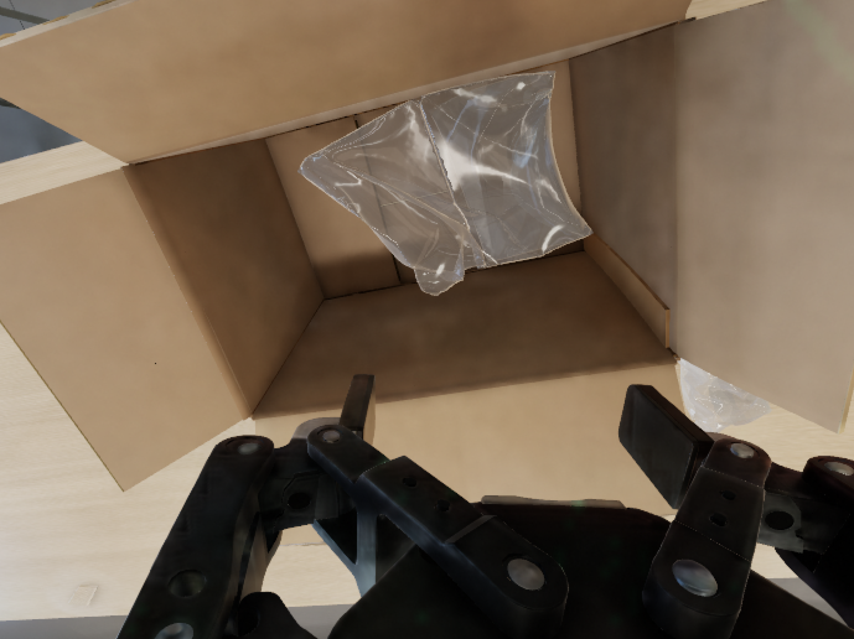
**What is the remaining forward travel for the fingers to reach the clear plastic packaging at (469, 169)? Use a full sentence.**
To be level with the clear plastic packaging at (469, 169), the gripper must still advance 0.296m.

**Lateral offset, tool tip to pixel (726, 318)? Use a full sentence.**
To line the gripper up with pixel (726, 318), it needs to move 0.156m right.

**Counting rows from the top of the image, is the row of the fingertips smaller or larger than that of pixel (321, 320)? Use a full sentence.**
The row number is larger for the fingertips.

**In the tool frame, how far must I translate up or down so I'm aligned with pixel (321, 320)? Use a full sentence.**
For the arm to point straight at pixel (321, 320), its up/down shift in the tool frame is 0.089m down.

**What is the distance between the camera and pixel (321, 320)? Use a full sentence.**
Along the camera's viewing axis, pixel (321, 320) is 0.544m out.

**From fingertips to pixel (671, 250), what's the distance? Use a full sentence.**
The straight-line distance between the gripper tips and pixel (671, 250) is 0.208m.

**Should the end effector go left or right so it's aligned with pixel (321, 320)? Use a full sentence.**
In the photo, pixel (321, 320) is found to the left of the gripper.

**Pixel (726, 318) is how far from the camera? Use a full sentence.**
Pixel (726, 318) lies at roughly 0.272m from the camera.

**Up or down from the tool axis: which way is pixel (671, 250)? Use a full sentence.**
To aim directly at pixel (671, 250), the end effector must shift, in its own frame, up.

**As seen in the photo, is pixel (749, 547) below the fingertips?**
Yes.

